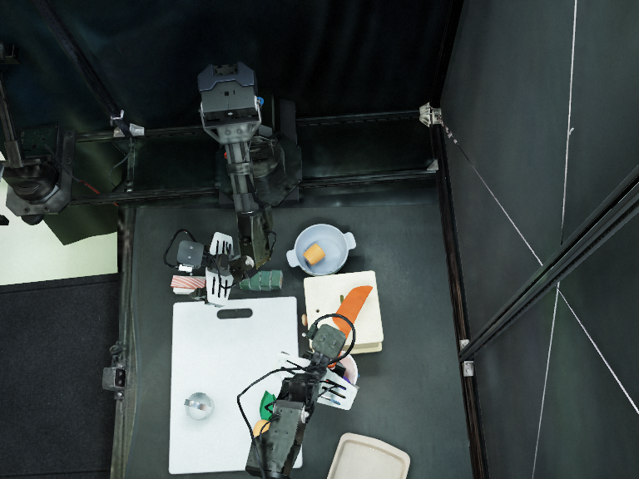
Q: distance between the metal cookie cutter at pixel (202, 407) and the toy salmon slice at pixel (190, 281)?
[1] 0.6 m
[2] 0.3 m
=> 2
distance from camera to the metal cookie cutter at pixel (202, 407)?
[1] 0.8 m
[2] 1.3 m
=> 2
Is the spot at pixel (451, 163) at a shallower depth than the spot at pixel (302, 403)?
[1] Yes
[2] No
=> 2
